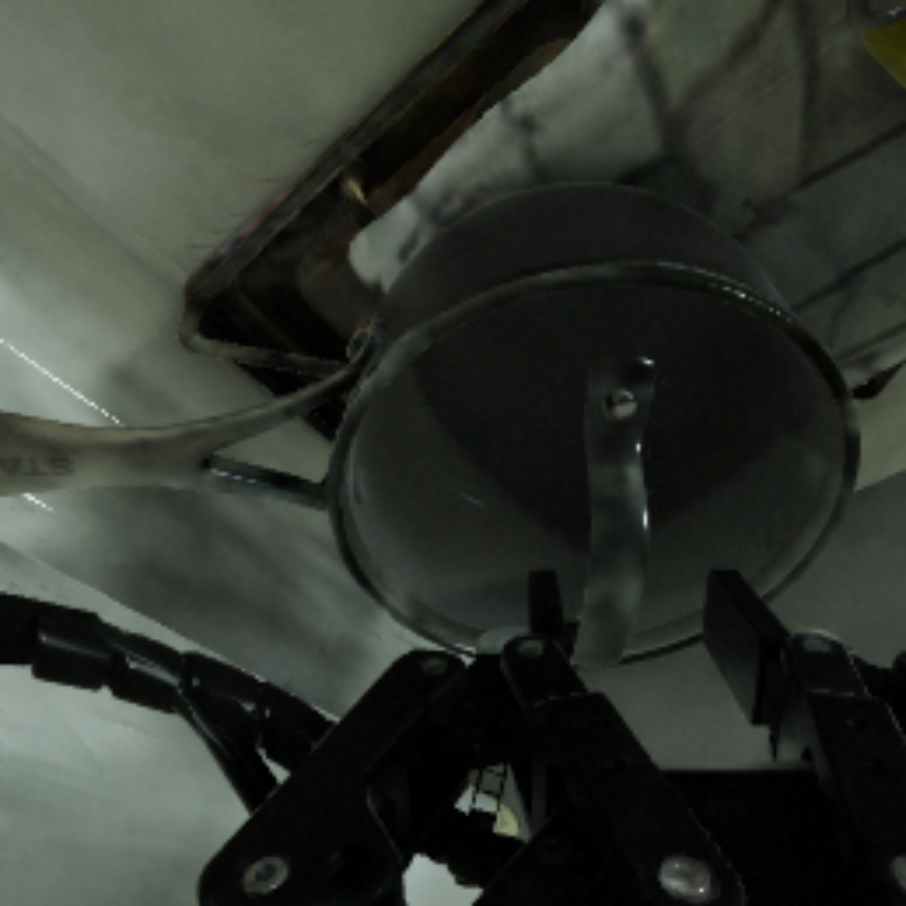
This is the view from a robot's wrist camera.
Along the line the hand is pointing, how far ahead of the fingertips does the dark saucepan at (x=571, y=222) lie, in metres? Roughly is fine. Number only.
0.04

